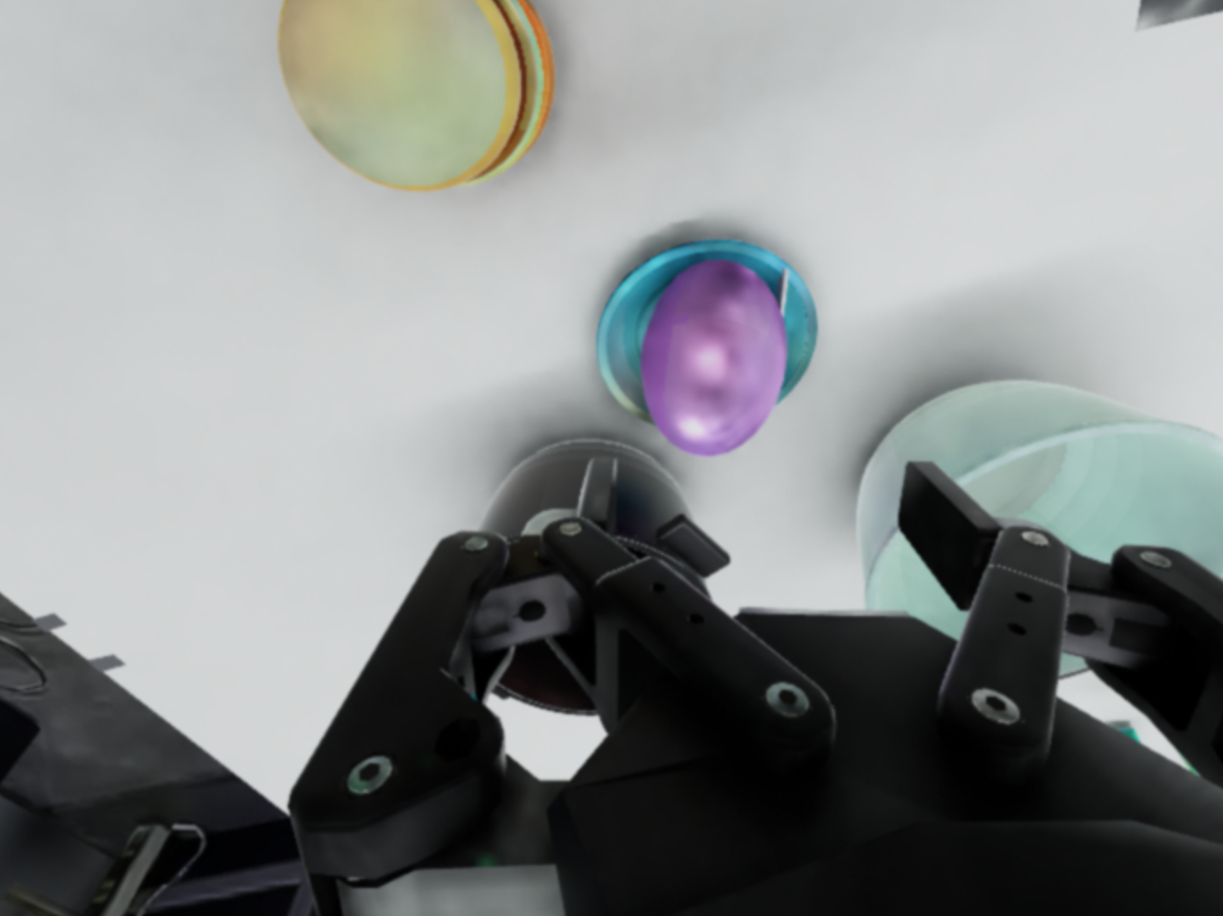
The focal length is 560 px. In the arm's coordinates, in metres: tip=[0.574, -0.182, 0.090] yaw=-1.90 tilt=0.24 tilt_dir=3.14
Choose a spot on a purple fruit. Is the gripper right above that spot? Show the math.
Purple fruit: pixel (699, 334)
Spot straight below the gripper: (732, 405)
Offset right in the picture ≈ -0.012 m
Offset up in the picture ≈ 0.023 m
Picture right, in the arm's axes = (cos(yaw), sin(yaw)) = (cos(-1.90), sin(-1.90)) = (-0.323, -0.946)
Picture up, in the arm's axes = (-sin(yaw), cos(yaw)) = (0.946, -0.323)
Move = offset right · picture right + offset up · picture up = -0.012 · (-0.323, -0.946) + 0.023 · (0.946, -0.323) = (0.026, 0.004) m
Target = tip + move = (0.574, -0.182) + (0.026, 0.004) = (0.600, -0.178) m
Distance to move = √(0.026² + 0.004²) = 0.026 m
Lined up (within 0.02 m)? 0.026 ≥ 0.02, so no
